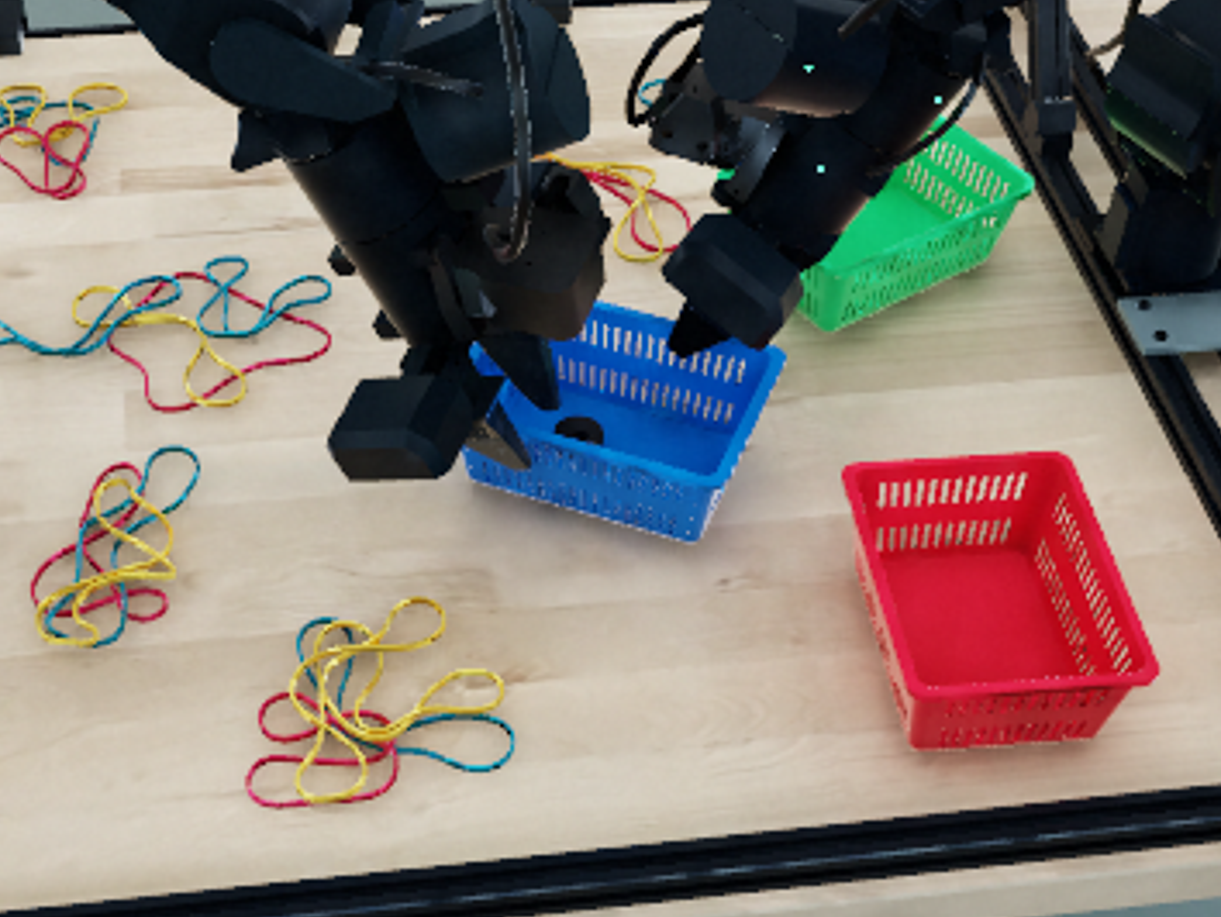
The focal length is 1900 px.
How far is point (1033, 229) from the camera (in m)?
1.16
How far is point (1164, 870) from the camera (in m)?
0.85
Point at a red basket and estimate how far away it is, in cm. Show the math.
Location: (988, 642)
Endpoints: (958, 455), (1044, 741)
Span in the image = √((1044 - 958)² + (741 - 455)²) = 299 px
Real span ≈ 14.8 cm
Distance = focal length · real span / span in the image = 1900 · 14.8 / 299 = 94.0 cm
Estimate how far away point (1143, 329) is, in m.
1.06
